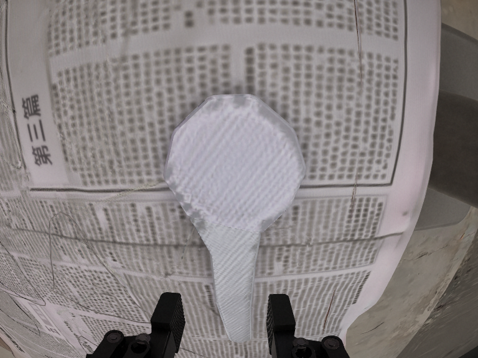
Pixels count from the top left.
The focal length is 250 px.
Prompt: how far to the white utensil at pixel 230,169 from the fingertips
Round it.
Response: roughly 0.06 m

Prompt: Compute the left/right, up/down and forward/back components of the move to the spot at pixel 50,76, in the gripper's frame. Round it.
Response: 0.07 m left, 0.10 m up, 0.01 m forward

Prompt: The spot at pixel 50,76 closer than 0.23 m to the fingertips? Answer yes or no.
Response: yes

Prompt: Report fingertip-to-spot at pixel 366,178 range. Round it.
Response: roughly 0.08 m

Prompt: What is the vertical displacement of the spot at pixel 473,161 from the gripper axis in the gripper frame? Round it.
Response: 0.05 m up

